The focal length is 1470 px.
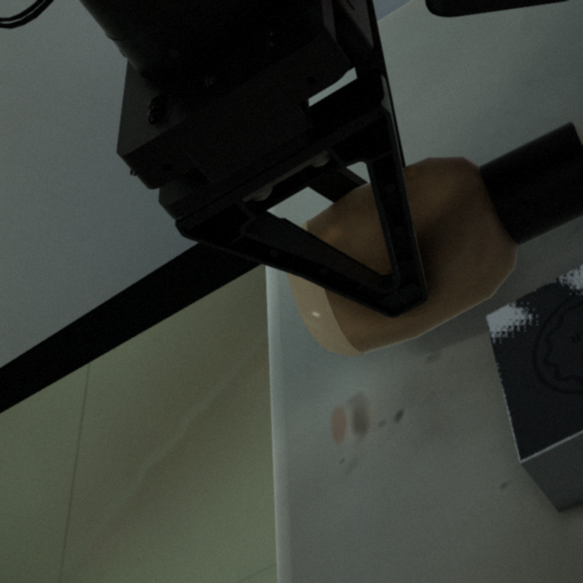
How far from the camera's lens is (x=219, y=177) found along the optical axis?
38.6cm

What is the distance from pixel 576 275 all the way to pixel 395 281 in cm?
5.3

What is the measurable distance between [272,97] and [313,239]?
0.067 meters

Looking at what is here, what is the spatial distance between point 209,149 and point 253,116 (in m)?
0.015

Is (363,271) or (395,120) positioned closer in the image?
(363,271)

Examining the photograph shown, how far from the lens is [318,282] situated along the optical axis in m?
0.430

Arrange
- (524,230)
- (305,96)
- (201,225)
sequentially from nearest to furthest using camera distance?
(305,96) → (201,225) → (524,230)

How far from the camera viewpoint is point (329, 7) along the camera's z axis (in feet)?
1.251

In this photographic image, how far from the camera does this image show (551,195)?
43.7 centimetres

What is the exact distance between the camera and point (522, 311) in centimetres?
42.1

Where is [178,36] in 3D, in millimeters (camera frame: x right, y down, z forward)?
(-30, -67, 387)

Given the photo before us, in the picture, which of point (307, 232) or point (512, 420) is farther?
point (307, 232)

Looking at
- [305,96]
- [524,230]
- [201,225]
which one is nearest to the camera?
[305,96]

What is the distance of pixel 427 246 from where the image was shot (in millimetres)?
445

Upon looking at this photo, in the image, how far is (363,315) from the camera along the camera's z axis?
0.450 meters

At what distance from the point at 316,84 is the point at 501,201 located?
0.307 feet

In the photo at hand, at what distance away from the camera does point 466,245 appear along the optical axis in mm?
440

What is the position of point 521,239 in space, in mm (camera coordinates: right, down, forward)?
(70, -16, 448)

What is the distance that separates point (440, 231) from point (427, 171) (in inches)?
0.86

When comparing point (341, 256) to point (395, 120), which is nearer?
point (341, 256)

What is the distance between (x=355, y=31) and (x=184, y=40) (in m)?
0.046

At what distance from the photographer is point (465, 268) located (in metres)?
0.440

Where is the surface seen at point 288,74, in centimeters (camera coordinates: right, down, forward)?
(-0.1, -5.4, 36.9)
